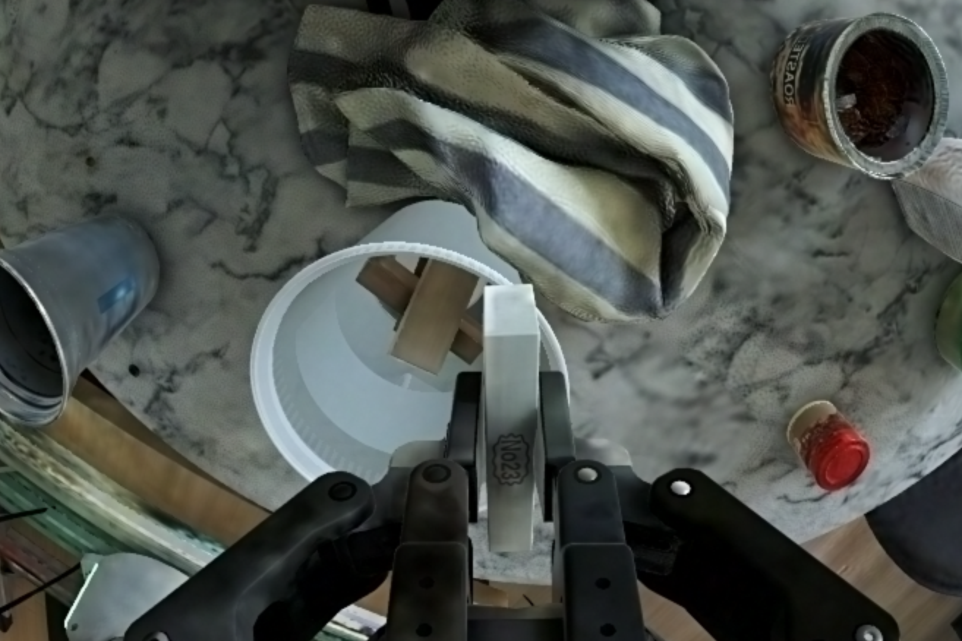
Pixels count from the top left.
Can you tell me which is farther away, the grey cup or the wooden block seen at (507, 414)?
The grey cup

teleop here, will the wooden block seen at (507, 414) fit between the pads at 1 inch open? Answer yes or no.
Yes

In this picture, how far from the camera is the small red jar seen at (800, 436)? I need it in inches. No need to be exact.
Around 14 inches

